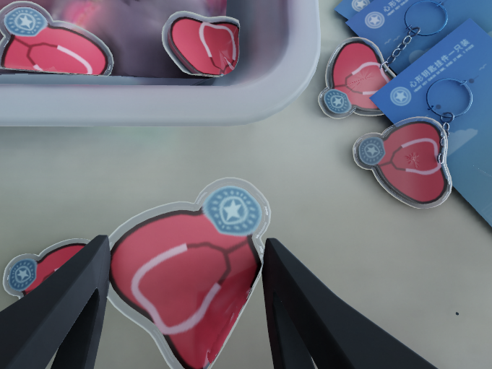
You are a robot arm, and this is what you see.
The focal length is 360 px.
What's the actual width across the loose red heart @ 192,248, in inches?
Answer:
2.1
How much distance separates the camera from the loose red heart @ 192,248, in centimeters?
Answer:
11.1
